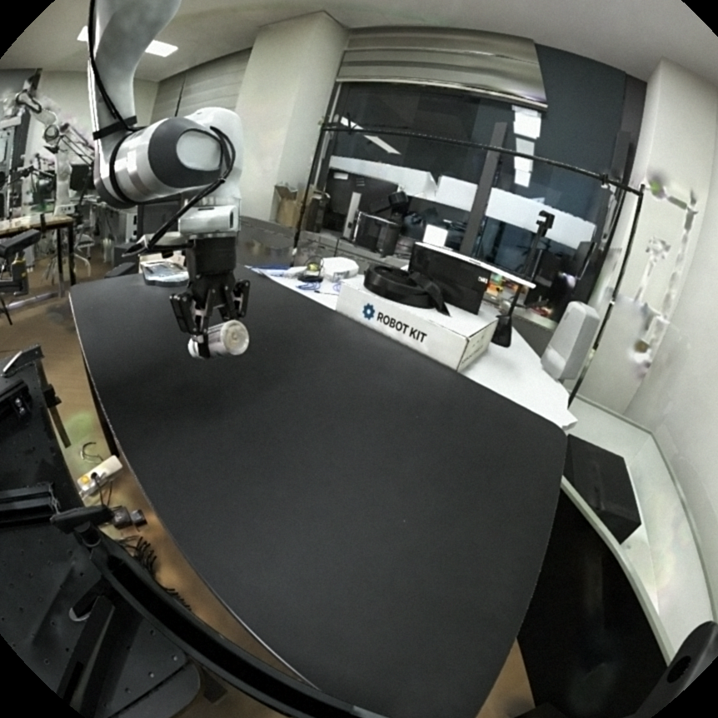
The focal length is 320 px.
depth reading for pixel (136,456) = 13.4 in.
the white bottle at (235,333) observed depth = 17.2 in.
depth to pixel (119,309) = 26.0 in.
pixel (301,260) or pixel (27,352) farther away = Pixel (301,260).
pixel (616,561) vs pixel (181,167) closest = Pixel (181,167).
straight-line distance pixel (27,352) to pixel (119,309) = 12.3 in.
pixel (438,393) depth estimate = 26.0 in.
